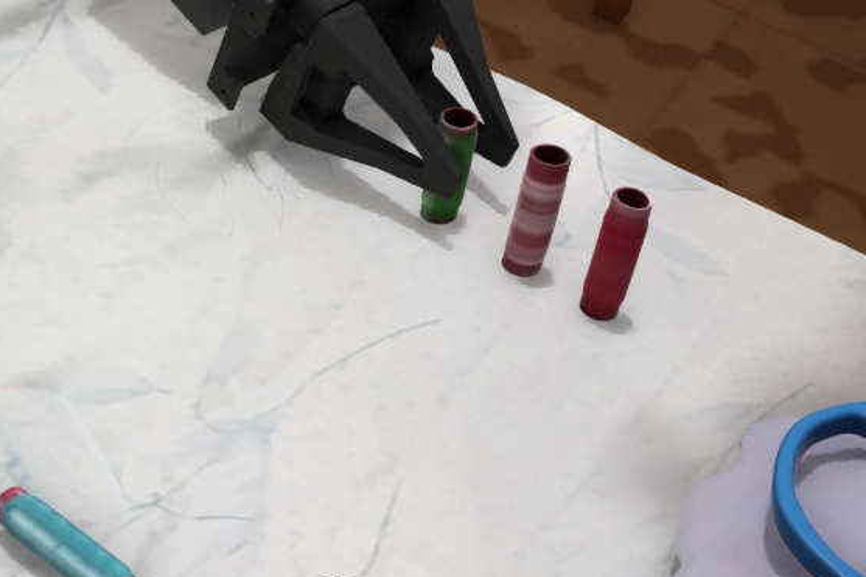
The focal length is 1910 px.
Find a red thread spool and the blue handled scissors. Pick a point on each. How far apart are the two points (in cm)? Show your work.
Red thread spool: pixel (597, 304), depth: about 72.8 cm
Blue handled scissors: pixel (781, 489), depth: about 61.5 cm
Gap across the image: about 7.8 cm
Depth gap = 72.8 - 61.5 = 11.3 cm
Distance = sqrt(gap across the image^2 + depth gap^2) = sqrt(7.8^2 + 11.3^2) = 13.7 cm
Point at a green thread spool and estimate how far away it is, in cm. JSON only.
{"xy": [451, 128], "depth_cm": 72.4}
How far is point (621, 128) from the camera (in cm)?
205.6
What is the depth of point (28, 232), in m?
0.72
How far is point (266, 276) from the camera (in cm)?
72.7
